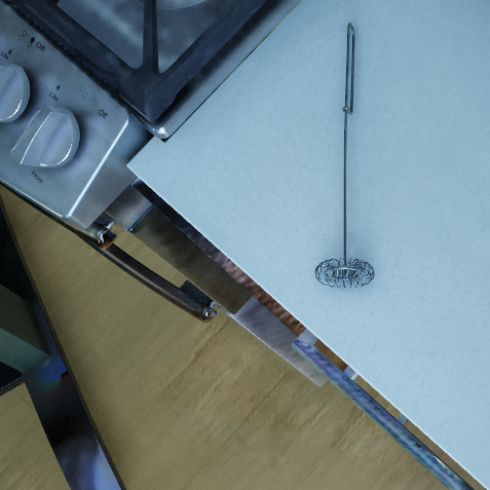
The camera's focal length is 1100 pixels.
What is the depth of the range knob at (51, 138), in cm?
91.4
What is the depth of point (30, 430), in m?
1.820
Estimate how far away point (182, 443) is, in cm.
176.7
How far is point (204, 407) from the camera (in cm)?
178.1
